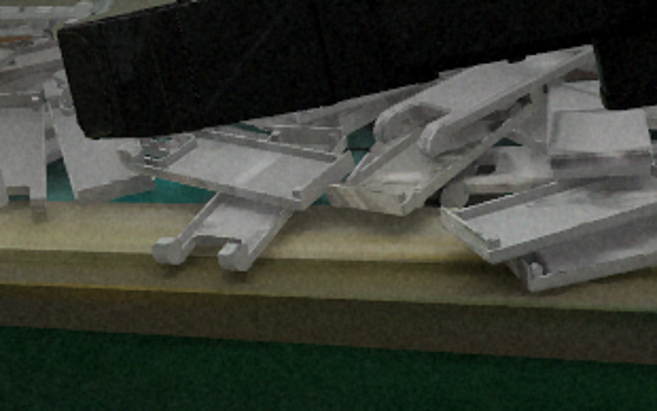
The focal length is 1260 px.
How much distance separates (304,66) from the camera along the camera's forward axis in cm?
24.3

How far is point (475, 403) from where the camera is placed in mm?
423

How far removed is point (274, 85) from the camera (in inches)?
9.71

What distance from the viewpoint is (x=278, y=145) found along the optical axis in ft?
1.80

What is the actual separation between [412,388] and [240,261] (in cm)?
8.6

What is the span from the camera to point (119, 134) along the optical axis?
10.64 inches

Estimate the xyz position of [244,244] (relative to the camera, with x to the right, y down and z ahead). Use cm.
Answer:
(-3.3, 1.5, 49.3)

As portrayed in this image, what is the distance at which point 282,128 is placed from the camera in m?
0.57

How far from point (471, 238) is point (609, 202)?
0.06m

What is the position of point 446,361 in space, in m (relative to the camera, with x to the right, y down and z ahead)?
(0.041, 0.054, 0.449)

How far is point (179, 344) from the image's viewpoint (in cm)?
48.3

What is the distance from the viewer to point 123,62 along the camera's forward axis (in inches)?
10.22

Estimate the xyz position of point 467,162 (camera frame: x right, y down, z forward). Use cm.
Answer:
(5.6, -1.8, 51.8)

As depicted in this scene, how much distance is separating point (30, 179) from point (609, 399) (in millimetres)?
296

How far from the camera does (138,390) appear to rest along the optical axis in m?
0.46
